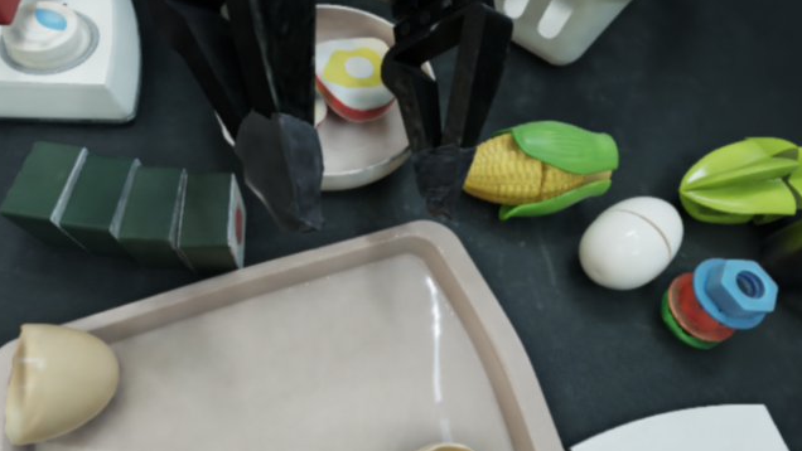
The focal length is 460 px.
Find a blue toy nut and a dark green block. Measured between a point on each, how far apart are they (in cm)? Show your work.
Blue toy nut: pixel (720, 287), depth ≈ 20.3 cm
Dark green block: pixel (48, 184), depth ≈ 19.3 cm
Gap in the image plane ≈ 29.4 cm
Depth gap = 20.3 − 19.3 = 1.0 cm
Straight-line distance = √(gap in the image plane² + depth gap²) = √(29.4² + 1.0²) = 29.4 cm
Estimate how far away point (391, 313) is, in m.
0.221
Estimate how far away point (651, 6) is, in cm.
34.4
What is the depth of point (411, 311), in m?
0.222
